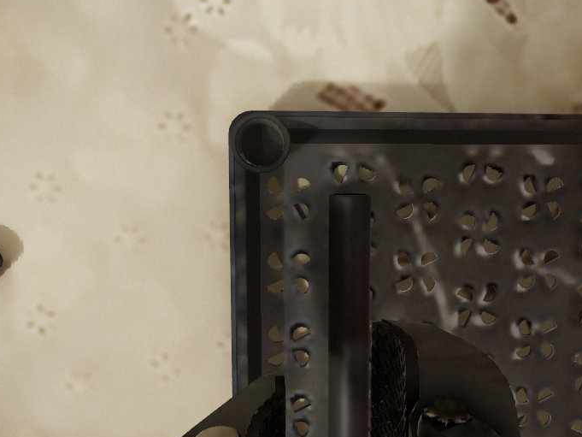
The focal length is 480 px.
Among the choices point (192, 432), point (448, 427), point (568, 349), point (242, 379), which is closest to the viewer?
point (448, 427)

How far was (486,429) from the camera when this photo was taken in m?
0.072

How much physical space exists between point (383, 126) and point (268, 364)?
8.9 centimetres

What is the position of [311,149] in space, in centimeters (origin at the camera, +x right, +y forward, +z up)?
(0.7, 16.0, 2.3)

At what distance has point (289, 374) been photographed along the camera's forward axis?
168 millimetres

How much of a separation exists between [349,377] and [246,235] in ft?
0.186

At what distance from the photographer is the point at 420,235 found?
164 mm

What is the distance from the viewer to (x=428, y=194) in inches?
6.41

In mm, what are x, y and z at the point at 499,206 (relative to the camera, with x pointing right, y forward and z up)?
(73, 164, 4)

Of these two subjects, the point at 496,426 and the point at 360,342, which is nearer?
the point at 496,426

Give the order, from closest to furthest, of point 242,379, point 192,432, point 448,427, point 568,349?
point 448,427
point 192,432
point 242,379
point 568,349

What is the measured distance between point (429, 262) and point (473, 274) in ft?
0.053

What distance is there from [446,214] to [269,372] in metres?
0.082

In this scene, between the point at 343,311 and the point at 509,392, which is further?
the point at 343,311

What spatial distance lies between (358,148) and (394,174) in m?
0.015

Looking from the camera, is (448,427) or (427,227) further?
(427,227)

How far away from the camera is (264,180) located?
0.528 ft

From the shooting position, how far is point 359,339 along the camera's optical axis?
0.154m

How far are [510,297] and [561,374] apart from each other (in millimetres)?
36

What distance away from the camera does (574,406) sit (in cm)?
17.2

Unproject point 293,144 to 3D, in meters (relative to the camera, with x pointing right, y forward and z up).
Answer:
(0.001, 0.160, 0.025)

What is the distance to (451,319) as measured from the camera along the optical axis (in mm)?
168

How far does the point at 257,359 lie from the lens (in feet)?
0.548
